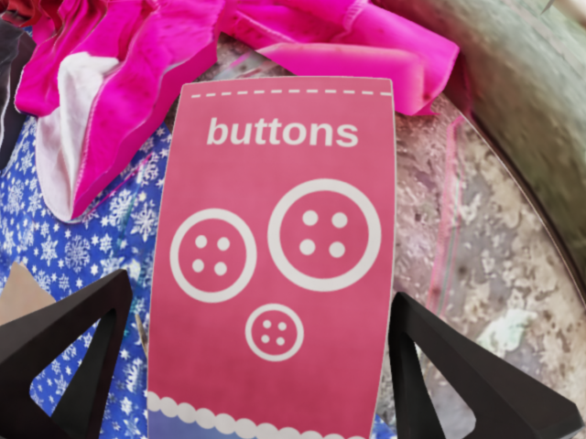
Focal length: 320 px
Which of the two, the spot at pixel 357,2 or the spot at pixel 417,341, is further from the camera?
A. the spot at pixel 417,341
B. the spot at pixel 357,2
B.
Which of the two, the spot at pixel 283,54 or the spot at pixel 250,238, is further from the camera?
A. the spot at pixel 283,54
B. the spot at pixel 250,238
A.
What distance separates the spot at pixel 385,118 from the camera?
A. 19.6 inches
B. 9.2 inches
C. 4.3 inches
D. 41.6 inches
C.
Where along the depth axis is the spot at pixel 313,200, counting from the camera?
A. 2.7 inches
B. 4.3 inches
B.
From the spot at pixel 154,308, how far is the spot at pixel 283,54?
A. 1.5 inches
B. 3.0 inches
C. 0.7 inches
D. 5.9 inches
D.
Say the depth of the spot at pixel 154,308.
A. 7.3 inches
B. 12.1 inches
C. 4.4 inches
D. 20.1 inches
C.
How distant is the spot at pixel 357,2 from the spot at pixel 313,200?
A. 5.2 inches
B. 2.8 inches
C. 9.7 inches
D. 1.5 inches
A.
